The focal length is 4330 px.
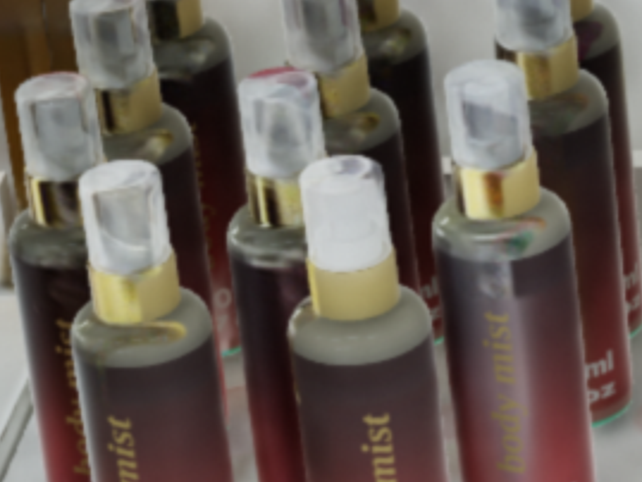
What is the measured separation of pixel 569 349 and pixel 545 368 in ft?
0.04

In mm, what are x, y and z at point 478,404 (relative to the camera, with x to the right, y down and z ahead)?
(55, 57, 1500)

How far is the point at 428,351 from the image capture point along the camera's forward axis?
1431mm

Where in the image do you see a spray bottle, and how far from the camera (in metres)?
[538, 378], 1.492 metres

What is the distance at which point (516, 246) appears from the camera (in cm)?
147.0

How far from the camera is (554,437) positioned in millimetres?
1504

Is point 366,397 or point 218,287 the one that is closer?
point 366,397

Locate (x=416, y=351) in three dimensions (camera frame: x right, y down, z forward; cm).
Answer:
(3.1, 3.6, 142.4)

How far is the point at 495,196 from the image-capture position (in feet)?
4.83

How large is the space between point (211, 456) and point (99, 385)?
4.7cm

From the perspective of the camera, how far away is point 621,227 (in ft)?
5.41

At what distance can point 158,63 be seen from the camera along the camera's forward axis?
1638mm

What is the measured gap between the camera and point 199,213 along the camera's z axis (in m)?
1.60

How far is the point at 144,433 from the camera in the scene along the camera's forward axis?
1.44m

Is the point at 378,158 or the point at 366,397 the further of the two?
the point at 378,158

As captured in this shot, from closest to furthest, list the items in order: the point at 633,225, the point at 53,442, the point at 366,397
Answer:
the point at 366,397 → the point at 53,442 → the point at 633,225

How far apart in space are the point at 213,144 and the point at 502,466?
21.5 cm

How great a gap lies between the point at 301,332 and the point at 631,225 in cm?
26.3
